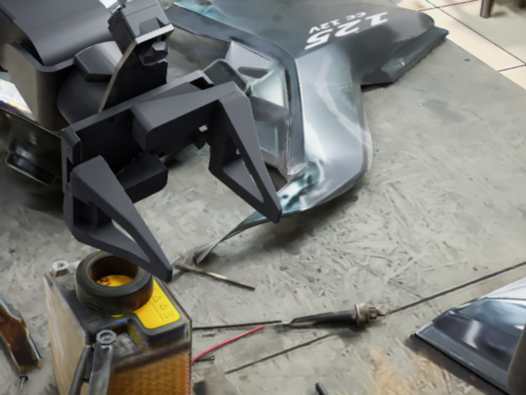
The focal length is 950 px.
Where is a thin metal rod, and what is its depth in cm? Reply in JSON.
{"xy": [237, 282], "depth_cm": 89.5}
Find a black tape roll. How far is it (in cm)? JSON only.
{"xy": [86, 273], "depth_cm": 66.8}
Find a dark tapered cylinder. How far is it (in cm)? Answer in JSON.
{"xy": [361, 310], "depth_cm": 85.0}
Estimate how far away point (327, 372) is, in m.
0.813
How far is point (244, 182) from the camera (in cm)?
60.5
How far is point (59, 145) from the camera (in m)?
0.919
